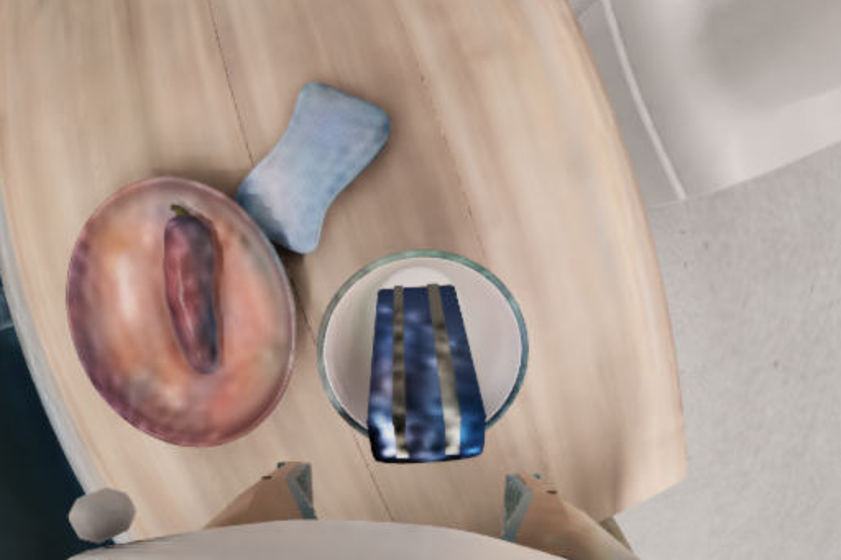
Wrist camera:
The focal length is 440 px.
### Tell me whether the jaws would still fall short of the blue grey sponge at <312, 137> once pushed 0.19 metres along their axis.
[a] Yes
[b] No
[b]

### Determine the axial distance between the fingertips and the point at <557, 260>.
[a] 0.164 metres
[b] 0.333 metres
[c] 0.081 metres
[a]

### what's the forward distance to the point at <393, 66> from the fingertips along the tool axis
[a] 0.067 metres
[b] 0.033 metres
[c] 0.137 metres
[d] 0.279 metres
[c]

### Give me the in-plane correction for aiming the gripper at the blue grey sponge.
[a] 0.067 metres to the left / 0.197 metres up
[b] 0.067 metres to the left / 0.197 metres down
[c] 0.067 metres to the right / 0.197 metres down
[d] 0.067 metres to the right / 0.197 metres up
[a]

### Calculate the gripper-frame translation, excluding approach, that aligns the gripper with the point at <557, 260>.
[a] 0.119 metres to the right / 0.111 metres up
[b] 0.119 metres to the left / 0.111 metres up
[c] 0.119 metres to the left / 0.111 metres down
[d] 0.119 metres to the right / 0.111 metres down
[a]

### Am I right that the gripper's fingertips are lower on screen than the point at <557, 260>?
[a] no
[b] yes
[b]

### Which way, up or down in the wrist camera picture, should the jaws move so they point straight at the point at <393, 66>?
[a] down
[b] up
[b]

